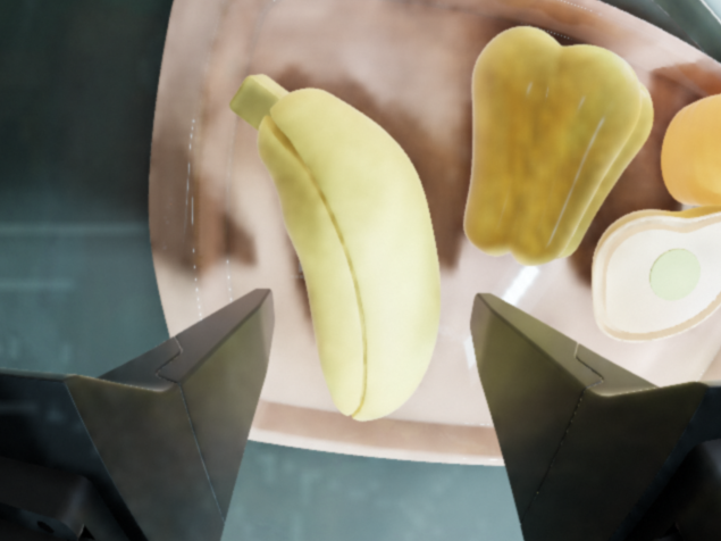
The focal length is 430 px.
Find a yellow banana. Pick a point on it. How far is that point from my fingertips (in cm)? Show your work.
Where the fingertips would meet: at (373, 309), depth: about 11.0 cm
Yellow banana: at (332, 160), depth: about 7.7 cm
Forward = object depth - fingertip depth = 7.7 - 11.0 = -3.3 cm
Right of the fingertips: about -1.0 cm
Down from the fingertips: about -2.7 cm
Total distance = sqrt(forward^2 + right^2 + down^2) = sqrt((-3.3)^2 + (-1.0)^2 + (-2.7)^2) = 4.4 cm
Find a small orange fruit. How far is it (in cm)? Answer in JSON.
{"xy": [715, 169], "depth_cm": 7.5}
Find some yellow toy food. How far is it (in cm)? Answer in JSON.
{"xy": [552, 181], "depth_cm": 8.4}
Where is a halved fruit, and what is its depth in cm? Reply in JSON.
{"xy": [642, 289], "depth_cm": 9.9}
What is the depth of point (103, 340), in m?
0.140
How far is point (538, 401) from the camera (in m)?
0.073
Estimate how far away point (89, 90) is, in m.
0.094
